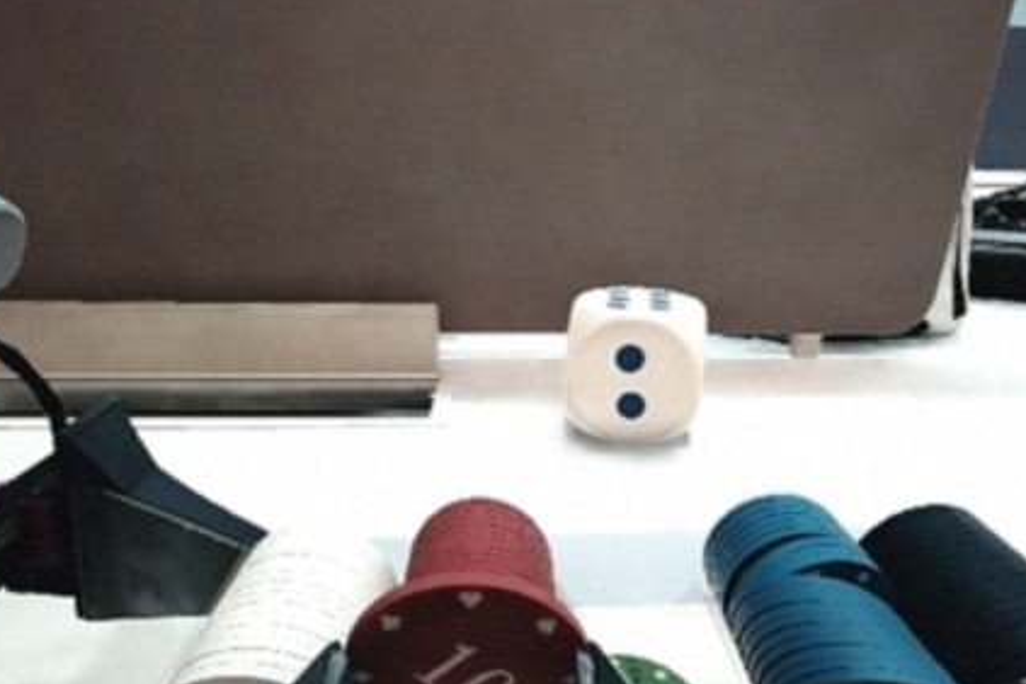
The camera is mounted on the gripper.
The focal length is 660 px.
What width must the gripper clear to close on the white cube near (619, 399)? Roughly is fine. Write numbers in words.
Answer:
eight centimetres
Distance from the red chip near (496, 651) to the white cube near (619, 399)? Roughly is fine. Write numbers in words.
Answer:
thirty-one centimetres
